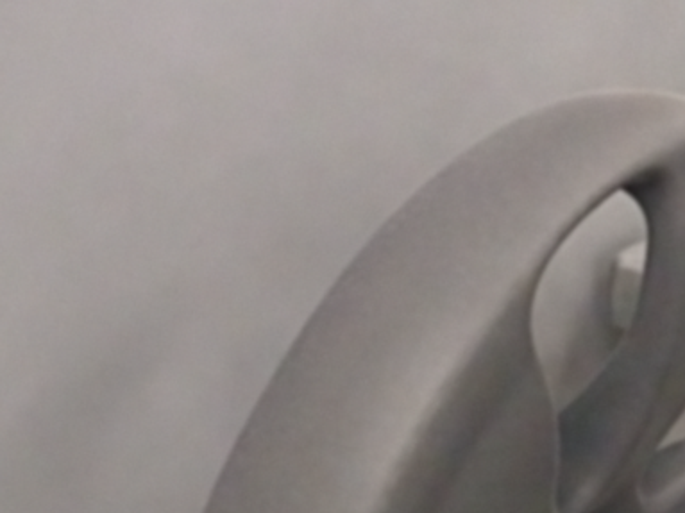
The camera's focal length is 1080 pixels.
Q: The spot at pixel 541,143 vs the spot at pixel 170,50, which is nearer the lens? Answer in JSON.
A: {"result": "spot at pixel 541,143"}
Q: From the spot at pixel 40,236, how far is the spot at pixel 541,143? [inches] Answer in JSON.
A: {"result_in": 5.0}
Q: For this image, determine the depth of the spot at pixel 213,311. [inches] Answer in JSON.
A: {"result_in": 13.1}
